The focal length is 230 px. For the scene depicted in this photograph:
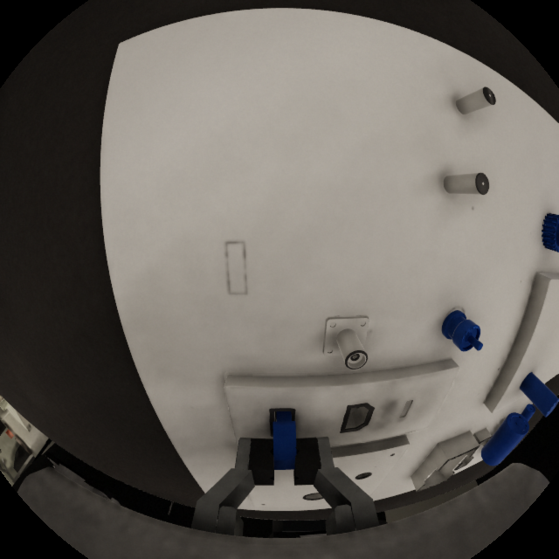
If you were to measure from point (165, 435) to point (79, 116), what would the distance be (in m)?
0.207

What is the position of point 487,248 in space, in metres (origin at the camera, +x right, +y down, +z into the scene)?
(0.098, -0.015, 0.078)

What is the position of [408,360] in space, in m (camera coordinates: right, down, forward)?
(0.062, 0.039, 0.095)

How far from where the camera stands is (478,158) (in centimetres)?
6.6

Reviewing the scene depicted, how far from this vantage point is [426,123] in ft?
0.208

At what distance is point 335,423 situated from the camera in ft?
0.317

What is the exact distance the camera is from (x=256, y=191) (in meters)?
0.074

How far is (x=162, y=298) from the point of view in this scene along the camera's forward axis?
8.6cm

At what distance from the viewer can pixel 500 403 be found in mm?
97

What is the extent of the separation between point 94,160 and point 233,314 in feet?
0.322

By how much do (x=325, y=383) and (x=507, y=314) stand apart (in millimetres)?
117

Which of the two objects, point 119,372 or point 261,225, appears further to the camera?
point 119,372

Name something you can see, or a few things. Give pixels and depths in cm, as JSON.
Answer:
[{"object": "blue stepped cylinder", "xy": [462, 327], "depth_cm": 7.7}, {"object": "blue tapered block", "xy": [286, 434], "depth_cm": 8.1}]

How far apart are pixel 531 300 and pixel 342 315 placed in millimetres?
132

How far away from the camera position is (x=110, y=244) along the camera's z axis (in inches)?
3.11

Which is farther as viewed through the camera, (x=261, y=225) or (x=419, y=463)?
(x=419, y=463)

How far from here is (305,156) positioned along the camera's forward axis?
0.229 ft

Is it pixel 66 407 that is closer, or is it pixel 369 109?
pixel 369 109
